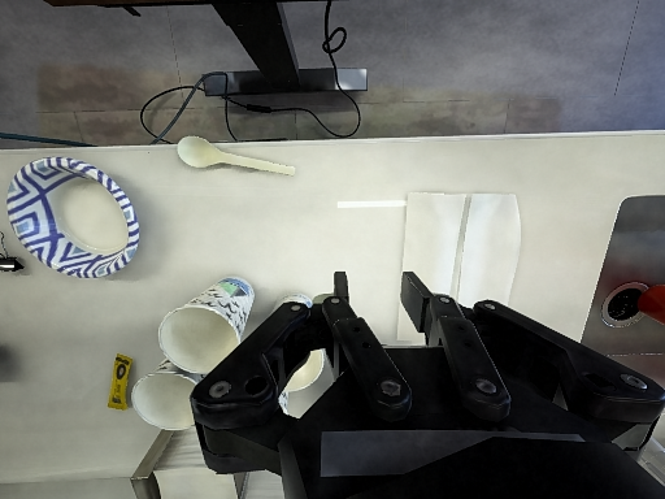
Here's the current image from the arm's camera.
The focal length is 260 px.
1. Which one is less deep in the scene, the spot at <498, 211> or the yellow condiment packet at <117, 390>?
spot at <498, 211>
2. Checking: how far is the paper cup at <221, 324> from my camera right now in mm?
368
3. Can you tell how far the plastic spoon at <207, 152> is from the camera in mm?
331
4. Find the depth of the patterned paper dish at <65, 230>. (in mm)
354
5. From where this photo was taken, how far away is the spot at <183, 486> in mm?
388
